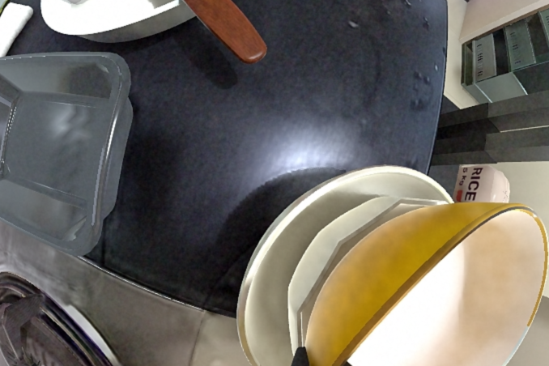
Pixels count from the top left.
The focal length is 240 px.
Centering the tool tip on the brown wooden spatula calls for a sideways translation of 5.6 centimetres to the left.
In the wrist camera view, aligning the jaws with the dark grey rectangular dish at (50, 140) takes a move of 19.4 centimetres to the left and 10.5 centimetres up.
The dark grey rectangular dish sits 12.0 centimetres from the camera.
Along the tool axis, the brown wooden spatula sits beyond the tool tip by 3.1 centimetres.
